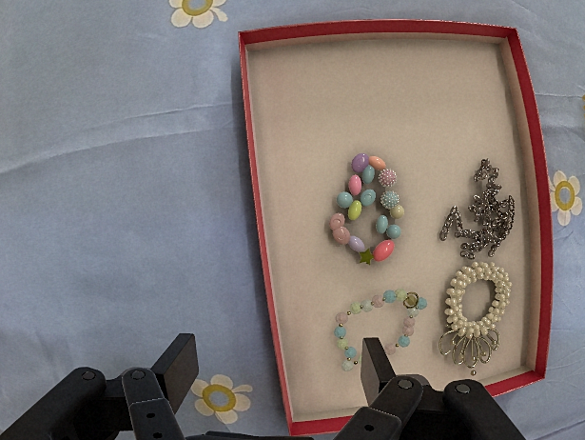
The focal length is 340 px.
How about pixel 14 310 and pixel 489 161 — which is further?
pixel 14 310

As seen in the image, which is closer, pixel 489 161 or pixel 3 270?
pixel 489 161

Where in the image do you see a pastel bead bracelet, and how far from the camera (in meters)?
(378, 303), 0.209 meters

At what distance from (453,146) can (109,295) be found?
0.28 m

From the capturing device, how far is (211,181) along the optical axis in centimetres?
22.7

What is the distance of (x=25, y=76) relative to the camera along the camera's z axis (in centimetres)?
23.2

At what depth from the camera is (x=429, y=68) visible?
223 mm

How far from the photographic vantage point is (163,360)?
117 mm

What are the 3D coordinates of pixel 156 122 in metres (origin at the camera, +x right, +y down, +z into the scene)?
(-0.100, -0.072, 0.230)

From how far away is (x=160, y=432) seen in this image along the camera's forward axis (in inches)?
2.64

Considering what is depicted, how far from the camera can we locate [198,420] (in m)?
0.24

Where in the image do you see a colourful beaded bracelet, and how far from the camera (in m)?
(388, 245), 0.217 m

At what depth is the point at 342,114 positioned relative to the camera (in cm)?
22.7

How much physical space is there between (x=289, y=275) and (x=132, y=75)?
0.639 ft

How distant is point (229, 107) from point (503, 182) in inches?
8.36

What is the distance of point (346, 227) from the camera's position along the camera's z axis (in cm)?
22.9

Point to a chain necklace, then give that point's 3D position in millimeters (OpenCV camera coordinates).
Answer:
[487,232], at (141, 9, 217)

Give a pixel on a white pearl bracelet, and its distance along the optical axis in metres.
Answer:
[455,312], 0.219 metres

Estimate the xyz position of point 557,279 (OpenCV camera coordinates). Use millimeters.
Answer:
(229, 51, 227)

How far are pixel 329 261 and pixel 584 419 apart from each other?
13.55 inches
